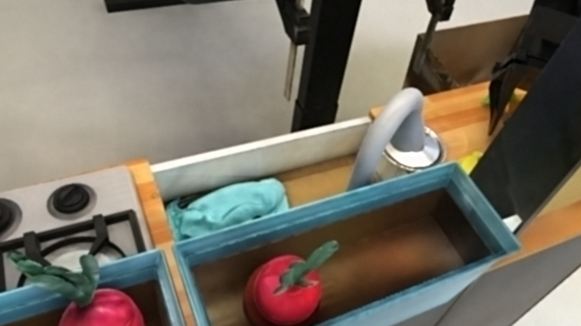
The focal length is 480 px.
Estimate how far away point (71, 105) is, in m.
1.405
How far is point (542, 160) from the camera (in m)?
0.456
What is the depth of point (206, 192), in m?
0.670
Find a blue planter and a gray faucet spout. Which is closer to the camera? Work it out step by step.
Blue planter: pixel (419, 244), depth ≈ 45.4 cm
Gray faucet spout: pixel (406, 113), depth ≈ 40.8 cm
Compare the depths: 40.8 < 45.4
Answer: gray faucet spout
